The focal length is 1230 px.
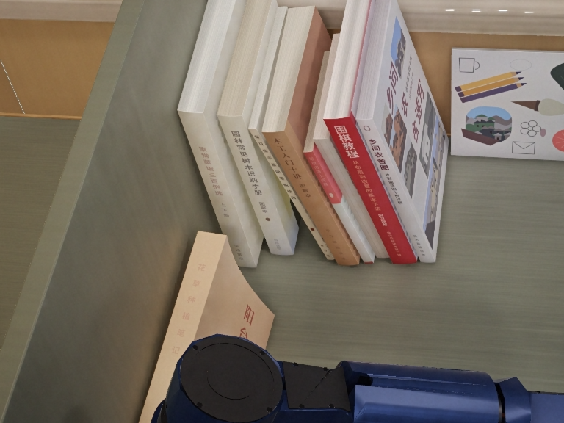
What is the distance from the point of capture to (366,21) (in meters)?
1.179

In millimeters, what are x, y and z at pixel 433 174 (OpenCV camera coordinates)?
(162, -40, 1308)

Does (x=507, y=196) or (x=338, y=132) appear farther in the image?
(x=507, y=196)

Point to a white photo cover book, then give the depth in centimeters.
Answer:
(391,100), 117.6 centimeters

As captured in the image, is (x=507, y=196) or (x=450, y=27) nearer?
(x=450, y=27)

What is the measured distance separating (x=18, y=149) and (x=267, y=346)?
0.417 m

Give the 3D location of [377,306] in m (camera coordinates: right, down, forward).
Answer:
(0.099, 0.099, 1.271)

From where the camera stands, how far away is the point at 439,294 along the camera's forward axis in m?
1.270

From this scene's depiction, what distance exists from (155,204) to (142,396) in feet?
0.556

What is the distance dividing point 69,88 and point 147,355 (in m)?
0.458

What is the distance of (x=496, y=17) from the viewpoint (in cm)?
122.0

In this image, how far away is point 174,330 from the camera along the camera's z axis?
1115 mm

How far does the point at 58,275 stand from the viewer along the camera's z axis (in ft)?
2.866

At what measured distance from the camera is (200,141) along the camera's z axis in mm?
1147

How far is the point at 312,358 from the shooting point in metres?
1.244

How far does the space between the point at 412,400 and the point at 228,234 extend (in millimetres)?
482

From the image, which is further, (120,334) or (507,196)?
(507,196)

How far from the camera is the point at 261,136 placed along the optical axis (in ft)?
3.797
